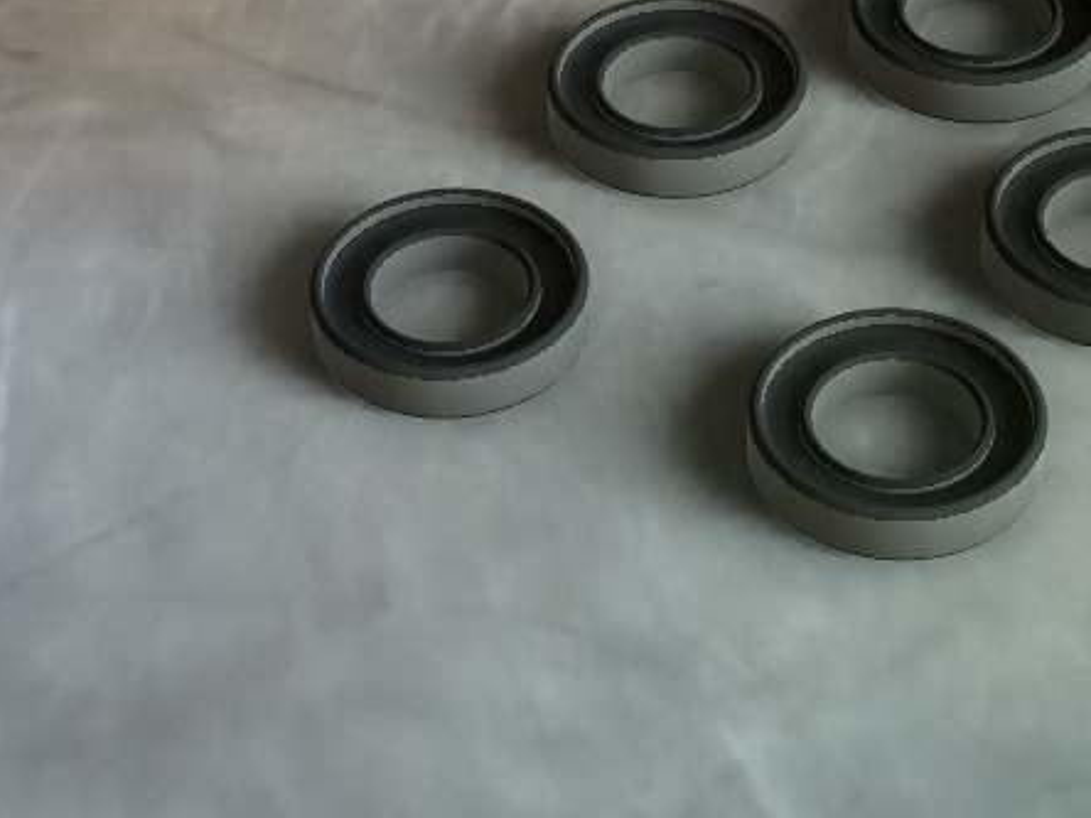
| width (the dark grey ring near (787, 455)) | 7.3 cm. |
